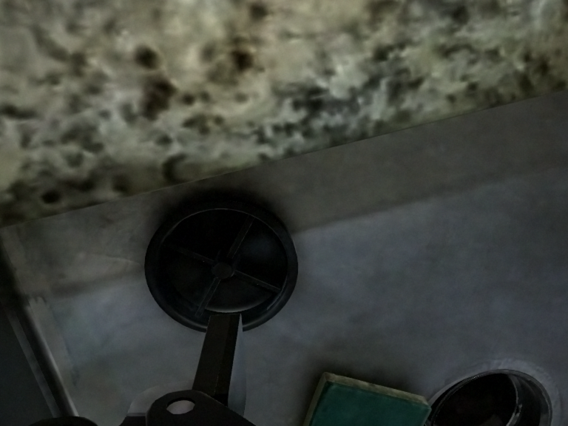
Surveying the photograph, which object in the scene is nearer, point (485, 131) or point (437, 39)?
point (437, 39)

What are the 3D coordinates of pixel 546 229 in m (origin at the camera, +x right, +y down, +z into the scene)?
(0.167, 0.011, 0.406)

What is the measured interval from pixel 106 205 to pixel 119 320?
0.233 feet

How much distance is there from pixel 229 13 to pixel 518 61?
93 mm

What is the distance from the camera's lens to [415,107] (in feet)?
0.68

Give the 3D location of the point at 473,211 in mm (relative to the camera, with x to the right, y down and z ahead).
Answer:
(117, -1, 395)

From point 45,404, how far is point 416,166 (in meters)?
0.26

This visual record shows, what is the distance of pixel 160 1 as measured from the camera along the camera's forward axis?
0.615ft

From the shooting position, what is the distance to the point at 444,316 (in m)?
0.42

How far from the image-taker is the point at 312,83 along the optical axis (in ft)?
0.66

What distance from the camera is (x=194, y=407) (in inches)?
4.30

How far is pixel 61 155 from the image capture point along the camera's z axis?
0.20m

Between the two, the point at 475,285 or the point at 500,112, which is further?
the point at 475,285

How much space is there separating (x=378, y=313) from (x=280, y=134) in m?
0.23

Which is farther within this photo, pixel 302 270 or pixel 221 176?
pixel 302 270

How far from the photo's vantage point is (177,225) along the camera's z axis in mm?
359

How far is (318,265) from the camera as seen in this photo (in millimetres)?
393
